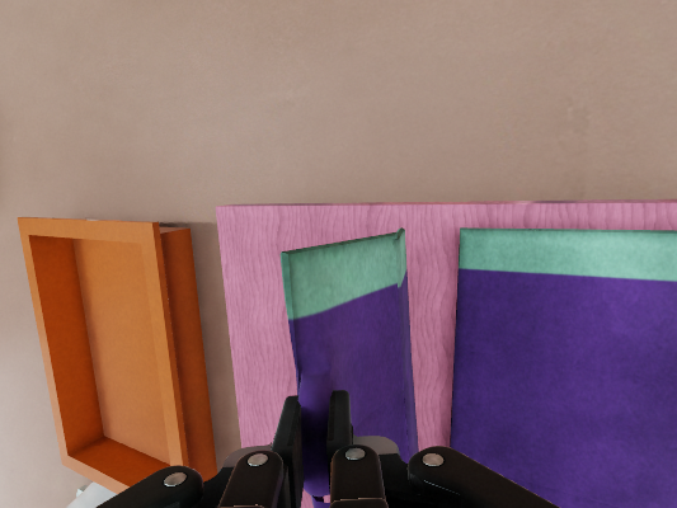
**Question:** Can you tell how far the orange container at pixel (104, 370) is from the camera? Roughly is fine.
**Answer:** About 27 inches.

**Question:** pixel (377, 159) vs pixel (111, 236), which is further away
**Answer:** That's pixel (111, 236).

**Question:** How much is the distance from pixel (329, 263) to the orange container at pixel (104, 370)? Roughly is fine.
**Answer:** About 24 inches, straight-line.

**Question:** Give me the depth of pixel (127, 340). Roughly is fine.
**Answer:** 25 inches.

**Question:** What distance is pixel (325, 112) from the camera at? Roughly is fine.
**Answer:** Looks like 16 inches.

